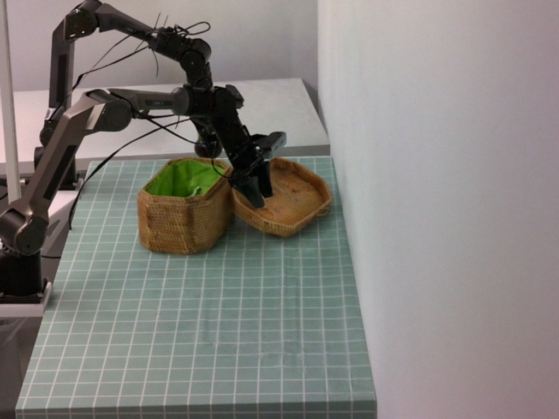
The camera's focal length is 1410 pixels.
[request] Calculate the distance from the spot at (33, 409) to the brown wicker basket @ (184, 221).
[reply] ~0.66 meters.
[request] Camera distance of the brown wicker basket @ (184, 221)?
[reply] ~2.88 meters.
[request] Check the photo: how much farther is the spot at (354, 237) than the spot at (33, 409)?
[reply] ~0.44 meters.
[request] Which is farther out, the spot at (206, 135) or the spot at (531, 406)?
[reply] The spot at (206, 135).
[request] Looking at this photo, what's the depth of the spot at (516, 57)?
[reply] ~1.05 meters.
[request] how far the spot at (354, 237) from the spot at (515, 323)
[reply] ~1.69 meters.
